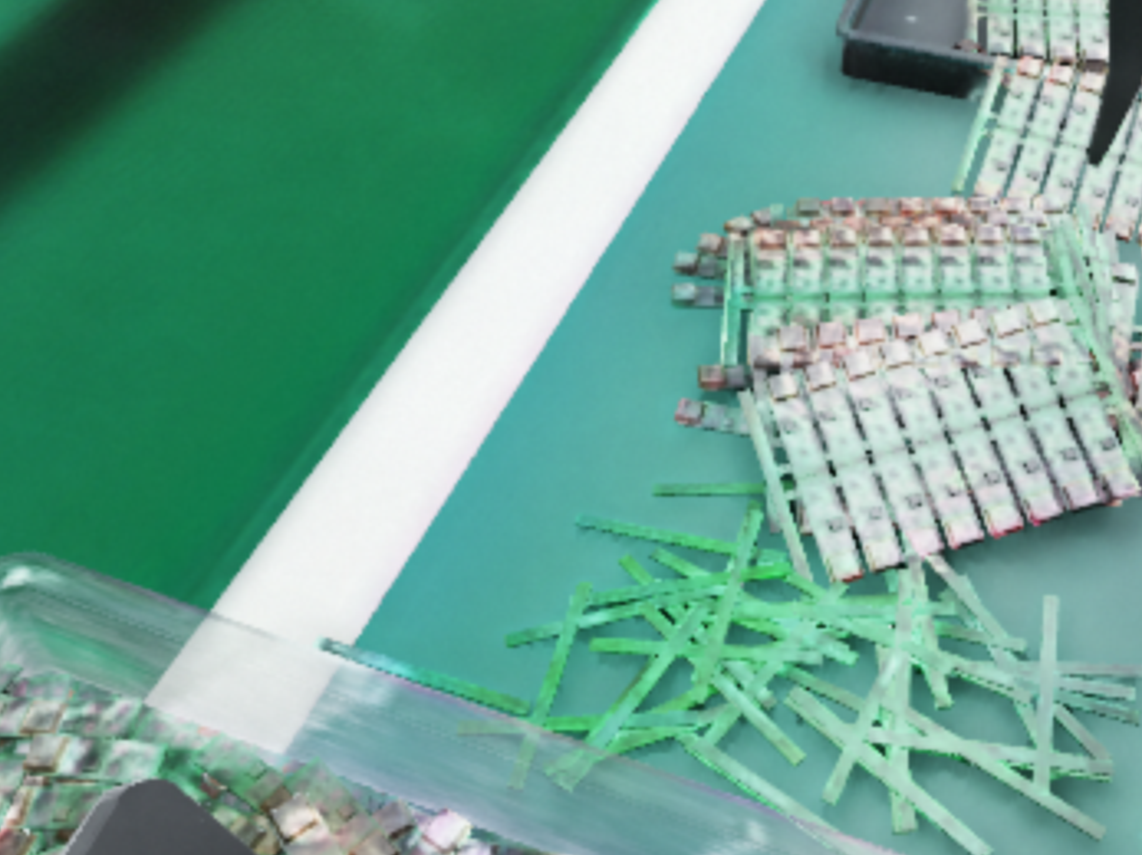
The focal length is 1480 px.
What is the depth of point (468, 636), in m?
0.40
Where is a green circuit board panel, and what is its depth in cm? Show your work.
Location: (919, 412)
Opposite edges: (770, 491), (1121, 384)
Span in the image = √((1121 − 770)² + (491 − 384)²) = 367 px
Actual span ≈ 10.9 cm
Depth = focal length × actual span ÷ span in the image = 1480 × 10.9 ÷ 367 = 44.0 cm
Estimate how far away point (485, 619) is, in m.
0.41
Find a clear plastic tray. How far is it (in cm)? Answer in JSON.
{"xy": [432, 731], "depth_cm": 34.9}
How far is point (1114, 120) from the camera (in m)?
0.35
